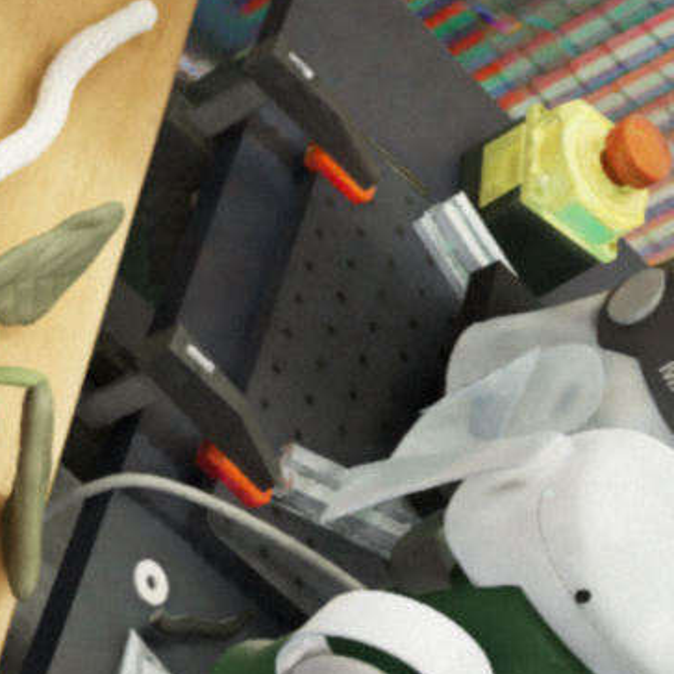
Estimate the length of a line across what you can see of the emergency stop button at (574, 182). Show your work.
Real size: about 9.4 cm
Edge pixels: (526, 111), (616, 244)
Size in pixels = sqrt((616 - 526)^2 + (244 - 111)^2) = 161 px
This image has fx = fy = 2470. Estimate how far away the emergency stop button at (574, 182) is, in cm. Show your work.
Depth = focal length * real size / size in pixels = 2470 * 9.4 / 161 = 144.2 cm
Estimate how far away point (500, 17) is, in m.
2.315
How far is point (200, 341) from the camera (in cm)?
123.2
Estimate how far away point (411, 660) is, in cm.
101.0
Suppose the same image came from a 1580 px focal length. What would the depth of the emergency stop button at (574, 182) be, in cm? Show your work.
Depth = focal length * real size / size in pixels = 1580 * 9.4 / 161 = 92.2 cm
